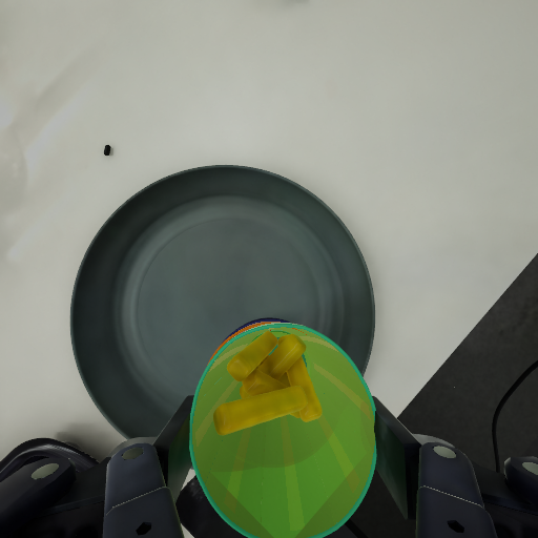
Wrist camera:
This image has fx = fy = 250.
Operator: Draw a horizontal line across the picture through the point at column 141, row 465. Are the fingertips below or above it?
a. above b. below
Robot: a. above
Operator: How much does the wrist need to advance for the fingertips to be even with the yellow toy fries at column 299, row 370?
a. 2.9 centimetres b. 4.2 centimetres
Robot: a. 2.9 centimetres
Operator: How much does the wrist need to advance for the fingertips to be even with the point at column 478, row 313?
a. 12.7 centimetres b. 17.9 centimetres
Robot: a. 12.7 centimetres
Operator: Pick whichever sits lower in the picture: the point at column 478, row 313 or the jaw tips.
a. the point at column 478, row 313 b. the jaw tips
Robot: b. the jaw tips
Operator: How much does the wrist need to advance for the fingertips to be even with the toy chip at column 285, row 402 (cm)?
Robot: 0.6 centimetres.
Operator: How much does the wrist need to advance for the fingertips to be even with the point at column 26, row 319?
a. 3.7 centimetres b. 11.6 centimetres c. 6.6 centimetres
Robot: b. 11.6 centimetres
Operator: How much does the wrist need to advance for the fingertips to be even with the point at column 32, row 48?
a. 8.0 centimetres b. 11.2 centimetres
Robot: b. 11.2 centimetres
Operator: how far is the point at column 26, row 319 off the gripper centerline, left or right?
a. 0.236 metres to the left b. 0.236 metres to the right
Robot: a. 0.236 metres to the left
